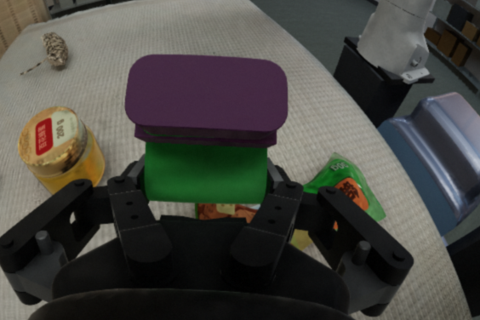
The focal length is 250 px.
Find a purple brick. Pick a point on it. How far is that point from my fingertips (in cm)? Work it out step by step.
Where the fingertips would meet: at (206, 171), depth: about 15.4 cm
Purple brick: at (244, 108), depth: about 8.8 cm
Forward = object depth - fingertip depth = 8.8 - 15.4 = -6.6 cm
Right of the fingertips: about 1.4 cm
Down from the fingertips: about -2.9 cm
Distance = sqrt(forward^2 + right^2 + down^2) = sqrt((-6.6)^2 + 1.4^2 + (-2.9)^2) = 7.3 cm
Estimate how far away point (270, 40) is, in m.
0.474
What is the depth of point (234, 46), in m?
0.454
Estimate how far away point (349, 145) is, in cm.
29.9
